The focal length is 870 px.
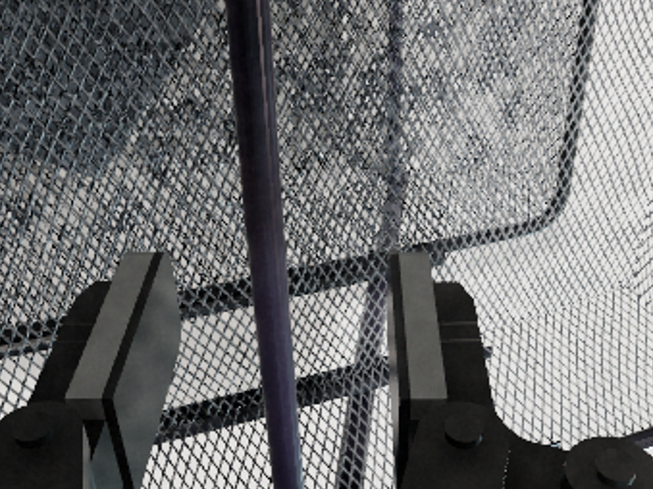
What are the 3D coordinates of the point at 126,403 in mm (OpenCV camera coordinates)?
(-29, 23, 126)

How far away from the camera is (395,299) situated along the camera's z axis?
0.14 meters

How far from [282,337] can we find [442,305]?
42 mm

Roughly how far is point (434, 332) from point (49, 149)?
12.6 cm

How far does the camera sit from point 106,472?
12.3 centimetres

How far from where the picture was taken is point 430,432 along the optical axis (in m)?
0.11

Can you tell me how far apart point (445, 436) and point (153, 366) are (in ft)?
0.17

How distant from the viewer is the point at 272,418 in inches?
7.16

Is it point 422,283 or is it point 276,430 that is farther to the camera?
point 276,430

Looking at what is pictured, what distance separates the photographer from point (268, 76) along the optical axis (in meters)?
0.14

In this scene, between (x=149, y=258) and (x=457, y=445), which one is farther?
(x=149, y=258)

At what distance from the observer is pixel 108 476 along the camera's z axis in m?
0.12

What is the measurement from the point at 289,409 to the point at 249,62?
0.249 ft

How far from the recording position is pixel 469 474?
10.6cm

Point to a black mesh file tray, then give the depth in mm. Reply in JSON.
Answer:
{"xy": [264, 283], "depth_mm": 163}

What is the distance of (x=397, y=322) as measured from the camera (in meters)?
0.13

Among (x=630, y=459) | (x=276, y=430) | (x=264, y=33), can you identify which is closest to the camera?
(x=630, y=459)

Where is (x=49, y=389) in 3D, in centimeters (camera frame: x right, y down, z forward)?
(-4.0, 2.1, 12.7)
